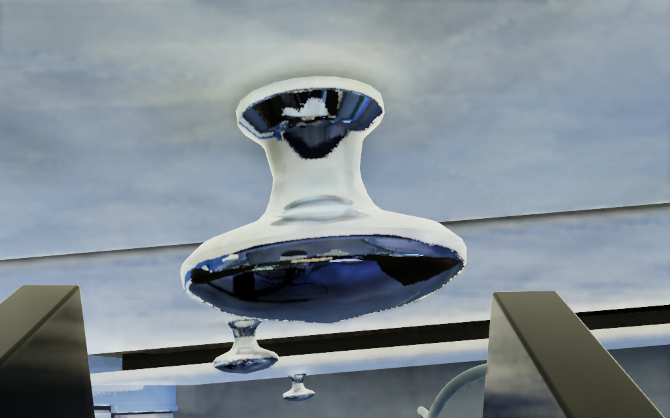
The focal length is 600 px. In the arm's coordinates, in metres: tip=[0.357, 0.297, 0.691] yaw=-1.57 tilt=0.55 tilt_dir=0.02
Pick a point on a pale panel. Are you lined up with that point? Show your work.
Pale panel: at (466, 348)
Where the gripper would land: (338, 376)
Error right in the picture ≈ 0.094 m
Error up in the picture ≈ 0.018 m
Picture right, in the arm's axes = (cos(yaw), sin(yaw)) = (cos(-1.57), sin(-1.57)) = (0.001, -1.000)
Picture up, in the arm's axes = (-sin(yaw), cos(yaw)) = (1.000, 0.001)
Move = error right · picture right + error up · picture up = 0.094 · (0.001, -1.000) + 0.018 · (1.000, 0.001) = (0.018, -0.094) m
New position = tip + move = (0.357, 0.297) + (0.018, -0.094) = (0.375, 0.203) m
Length of the move = √(0.018² + (-0.094)²) = 0.096 m
Lined up (within 0.02 m)? 0.096 ≥ 0.02, so no
